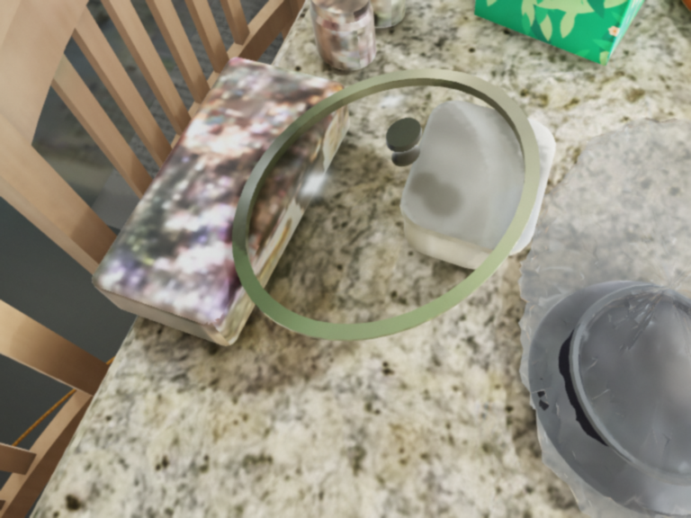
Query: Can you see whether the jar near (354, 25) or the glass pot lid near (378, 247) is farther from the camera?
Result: jar
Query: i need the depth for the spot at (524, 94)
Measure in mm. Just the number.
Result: 521
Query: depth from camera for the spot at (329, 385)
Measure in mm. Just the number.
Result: 444
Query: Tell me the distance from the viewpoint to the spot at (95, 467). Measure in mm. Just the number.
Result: 437
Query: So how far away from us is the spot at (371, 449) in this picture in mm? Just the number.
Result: 424
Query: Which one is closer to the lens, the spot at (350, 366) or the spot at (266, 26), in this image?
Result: spot at (350, 366)
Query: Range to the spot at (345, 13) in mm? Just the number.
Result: 489
